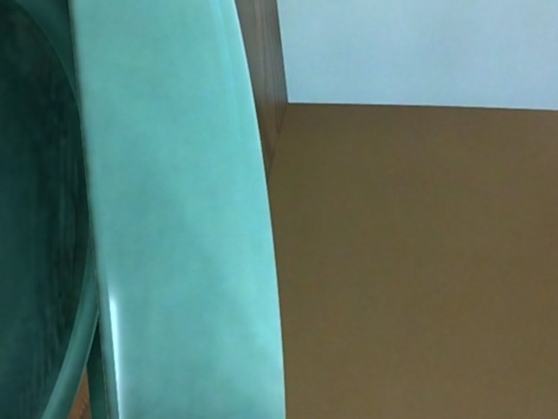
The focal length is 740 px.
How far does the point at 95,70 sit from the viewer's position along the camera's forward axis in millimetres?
75

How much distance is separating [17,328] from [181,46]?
123 millimetres

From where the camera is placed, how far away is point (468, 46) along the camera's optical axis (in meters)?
0.54

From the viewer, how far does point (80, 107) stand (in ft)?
0.24

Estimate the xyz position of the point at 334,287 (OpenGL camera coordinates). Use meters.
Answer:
(0.038, -0.053, -0.511)

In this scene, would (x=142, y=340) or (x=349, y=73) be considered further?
(x=349, y=73)

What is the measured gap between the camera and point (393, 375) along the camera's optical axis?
1.532ft

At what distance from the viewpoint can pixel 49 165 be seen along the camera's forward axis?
18.9 centimetres

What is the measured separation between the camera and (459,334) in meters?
0.48

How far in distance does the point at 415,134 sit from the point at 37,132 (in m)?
0.44

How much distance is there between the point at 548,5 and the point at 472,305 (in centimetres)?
21.1

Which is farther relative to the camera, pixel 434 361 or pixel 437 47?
pixel 437 47

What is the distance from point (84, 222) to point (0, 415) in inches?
2.20

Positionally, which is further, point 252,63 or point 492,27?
point 492,27

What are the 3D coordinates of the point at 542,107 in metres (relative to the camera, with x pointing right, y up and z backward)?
(0.207, 0.080, -0.576)

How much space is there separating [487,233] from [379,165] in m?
0.10

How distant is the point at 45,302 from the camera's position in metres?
0.20

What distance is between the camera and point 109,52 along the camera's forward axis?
0.249 ft

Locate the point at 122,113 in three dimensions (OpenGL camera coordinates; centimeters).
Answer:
(-1.6, 1.0, -7.5)

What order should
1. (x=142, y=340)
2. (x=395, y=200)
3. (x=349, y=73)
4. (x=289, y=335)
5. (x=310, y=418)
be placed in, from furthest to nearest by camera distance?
(x=349, y=73) → (x=395, y=200) → (x=289, y=335) → (x=310, y=418) → (x=142, y=340)

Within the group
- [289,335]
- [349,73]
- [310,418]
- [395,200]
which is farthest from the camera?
[349,73]

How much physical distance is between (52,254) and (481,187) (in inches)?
15.93

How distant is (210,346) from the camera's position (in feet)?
0.26
